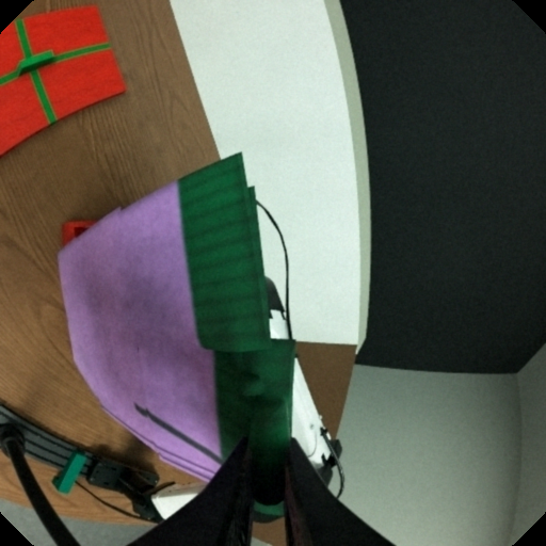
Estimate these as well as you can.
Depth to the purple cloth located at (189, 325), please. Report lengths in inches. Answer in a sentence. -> I'd say 3.9 inches.
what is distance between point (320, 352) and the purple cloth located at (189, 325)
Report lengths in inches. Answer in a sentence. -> It's about 41.7 inches.
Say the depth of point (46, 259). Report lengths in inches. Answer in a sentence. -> Its depth is about 10.4 inches.
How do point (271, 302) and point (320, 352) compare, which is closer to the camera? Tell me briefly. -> Looks like point (271, 302).
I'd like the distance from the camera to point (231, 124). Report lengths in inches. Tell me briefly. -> 22.1 inches, roughly.
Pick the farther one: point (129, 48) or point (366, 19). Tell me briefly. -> Point (366, 19).
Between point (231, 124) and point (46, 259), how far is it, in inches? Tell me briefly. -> approx 20.6 inches
